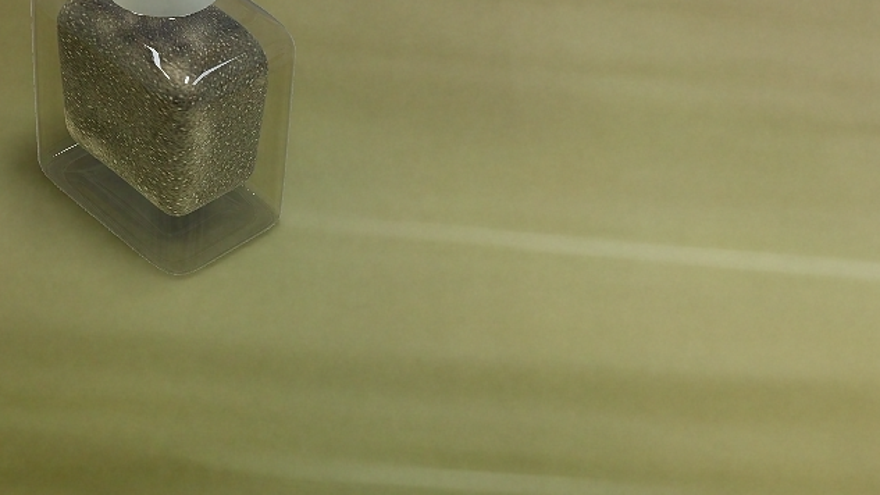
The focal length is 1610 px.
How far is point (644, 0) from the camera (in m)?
0.296
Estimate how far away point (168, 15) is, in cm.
21.2
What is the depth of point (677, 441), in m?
0.213
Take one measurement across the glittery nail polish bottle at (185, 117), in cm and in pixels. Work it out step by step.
True size: about 3.8 cm
Edge pixels: (34, 105), (288, 126)
Apparent size = sqrt((288 - 34)^2 + (126 - 105)^2) = 255 px
